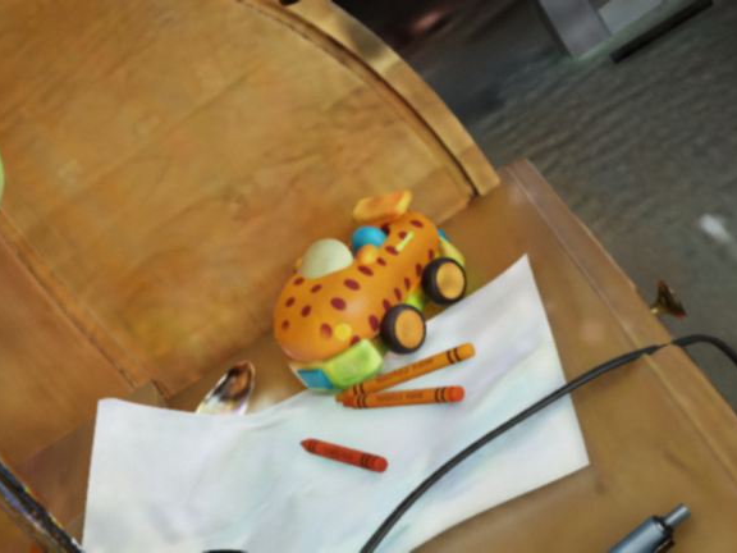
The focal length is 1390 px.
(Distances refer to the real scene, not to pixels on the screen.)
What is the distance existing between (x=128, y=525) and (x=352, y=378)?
144mm

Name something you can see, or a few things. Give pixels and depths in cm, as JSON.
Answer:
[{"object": "orange toy", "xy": [370, 318], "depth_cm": 76.4}, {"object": "pen", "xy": [650, 533], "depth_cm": 51.7}, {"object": "red crayon", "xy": [335, 452], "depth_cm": 71.1}, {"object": "orange crayon", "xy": [427, 365], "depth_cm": 73.6}]

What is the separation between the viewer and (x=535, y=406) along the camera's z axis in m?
0.627

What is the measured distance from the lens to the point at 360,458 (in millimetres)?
690

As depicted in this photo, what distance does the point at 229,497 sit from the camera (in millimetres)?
740

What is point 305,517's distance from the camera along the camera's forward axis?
27.17 inches

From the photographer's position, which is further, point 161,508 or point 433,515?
point 161,508

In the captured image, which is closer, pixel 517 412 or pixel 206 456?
pixel 517 412

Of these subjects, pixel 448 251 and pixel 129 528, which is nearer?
pixel 129 528

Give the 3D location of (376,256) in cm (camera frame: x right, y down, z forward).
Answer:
(0.5, -1.1, 77.3)

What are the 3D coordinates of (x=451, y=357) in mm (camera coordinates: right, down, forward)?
(43, 43, 728)

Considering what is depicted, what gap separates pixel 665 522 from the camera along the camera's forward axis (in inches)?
20.40

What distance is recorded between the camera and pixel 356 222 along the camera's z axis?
33.00 inches

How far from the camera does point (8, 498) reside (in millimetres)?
516

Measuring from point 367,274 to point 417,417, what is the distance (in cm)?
10.0

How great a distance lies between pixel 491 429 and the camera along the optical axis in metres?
0.655

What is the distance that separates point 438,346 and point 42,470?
30.3cm

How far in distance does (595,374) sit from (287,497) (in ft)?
0.604
